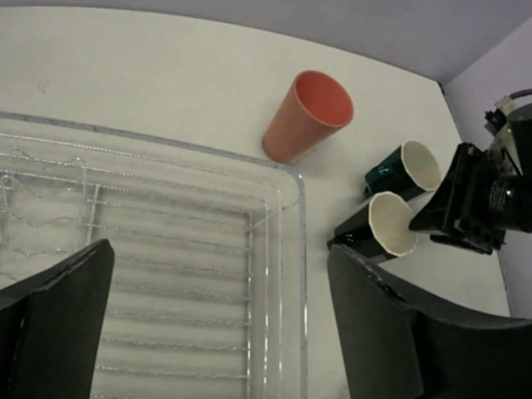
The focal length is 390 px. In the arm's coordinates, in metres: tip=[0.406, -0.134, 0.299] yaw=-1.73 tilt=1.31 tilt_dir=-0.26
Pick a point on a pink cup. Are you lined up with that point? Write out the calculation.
Pink cup: pixel (292, 122)
Spot straight below the gripper: (132, 322)
Gap right in the picture: about 0.160 m
Gap up in the picture: about 0.239 m
Picture right, in the arm's axes = (cos(yaw), sin(yaw)) = (cos(-1.73), sin(-1.73)) = (-0.159, -0.987)
Picture up, in the arm's axes = (-sin(yaw), cos(yaw)) = (0.987, -0.159)
Move = gap right * picture right + gap up * picture up = 0.160 * (-0.159, -0.987) + 0.239 * (0.987, -0.159) = (0.210, -0.196) m
Target = tip + move = (0.406, -0.134) + (0.210, -0.196) = (0.616, -0.330) m
Length of the move = sqrt(0.210^2 + (-0.196)^2) = 0.287 m
Lined up (within 0.02 m)? 0.287 >= 0.02, so no
